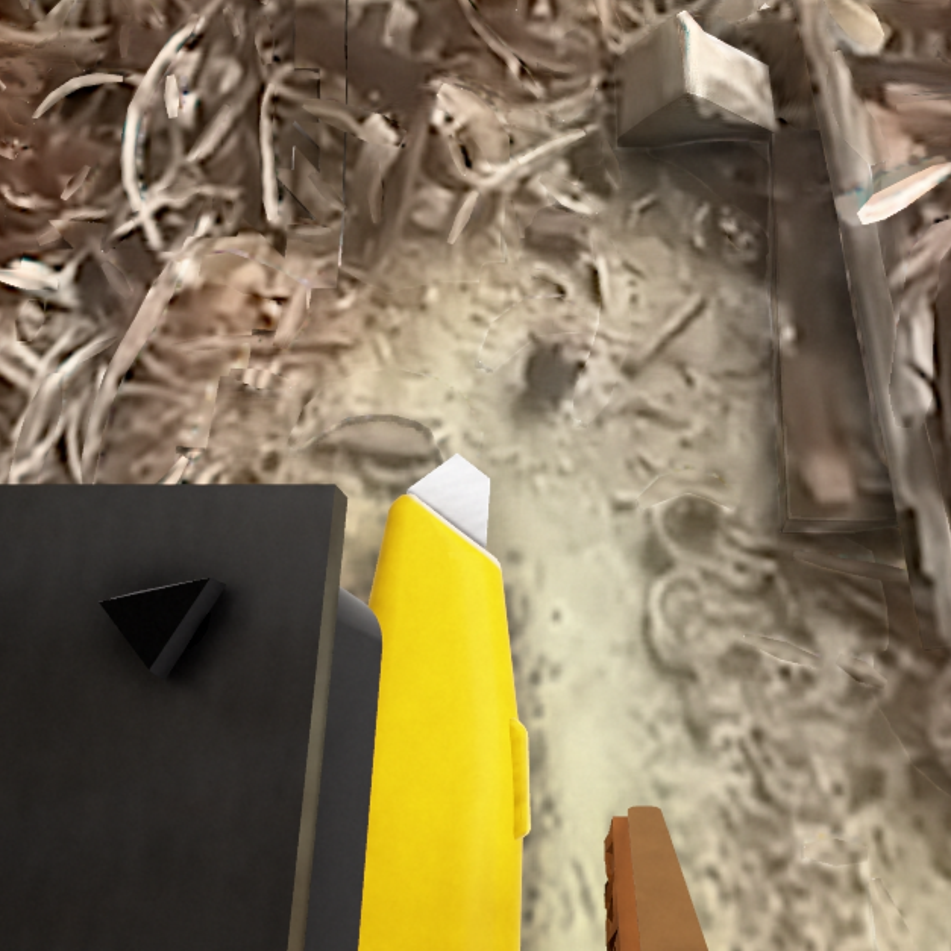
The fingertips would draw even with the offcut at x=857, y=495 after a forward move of 4.2 cm.
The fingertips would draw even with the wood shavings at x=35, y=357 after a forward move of 5.5 cm.
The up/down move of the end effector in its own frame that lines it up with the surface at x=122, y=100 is 11.8 cm up.
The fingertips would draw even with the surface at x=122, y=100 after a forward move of 7.4 cm.
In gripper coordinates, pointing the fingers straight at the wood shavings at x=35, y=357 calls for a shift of 7.9 cm to the left and 6.6 cm up.
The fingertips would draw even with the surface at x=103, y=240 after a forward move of 6.5 cm.
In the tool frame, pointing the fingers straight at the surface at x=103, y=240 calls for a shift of 7.1 cm to the left and 8.9 cm up.
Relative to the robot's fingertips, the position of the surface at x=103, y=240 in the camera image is higher.
